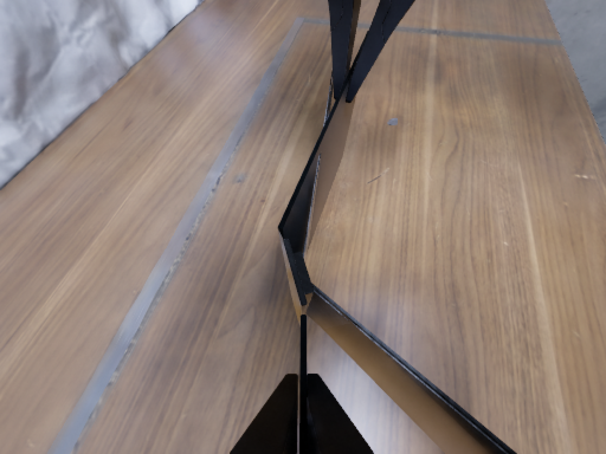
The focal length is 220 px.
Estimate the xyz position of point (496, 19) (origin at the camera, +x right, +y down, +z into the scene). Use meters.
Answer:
(0.382, -0.410, 0.442)

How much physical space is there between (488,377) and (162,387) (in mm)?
268

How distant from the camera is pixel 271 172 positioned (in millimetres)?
286

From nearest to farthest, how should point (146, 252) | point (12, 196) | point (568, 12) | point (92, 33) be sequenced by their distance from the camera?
point (146, 252), point (12, 196), point (92, 33), point (568, 12)

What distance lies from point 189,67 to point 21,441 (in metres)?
0.51

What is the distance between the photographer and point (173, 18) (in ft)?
1.52

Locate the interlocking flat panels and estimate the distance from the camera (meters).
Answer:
(298,258), 0.094 meters

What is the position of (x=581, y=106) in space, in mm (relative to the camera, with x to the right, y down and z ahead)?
(401, -173, 321)

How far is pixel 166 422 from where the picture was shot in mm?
176

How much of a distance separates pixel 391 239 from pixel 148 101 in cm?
42.4

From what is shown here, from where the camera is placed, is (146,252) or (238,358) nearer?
(238,358)

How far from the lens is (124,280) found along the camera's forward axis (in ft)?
0.75

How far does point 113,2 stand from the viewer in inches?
14.22

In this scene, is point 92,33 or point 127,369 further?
point 92,33

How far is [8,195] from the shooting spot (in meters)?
0.28

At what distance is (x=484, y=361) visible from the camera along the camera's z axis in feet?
0.61

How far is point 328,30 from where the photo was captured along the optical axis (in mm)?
444

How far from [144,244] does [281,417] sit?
25.6cm
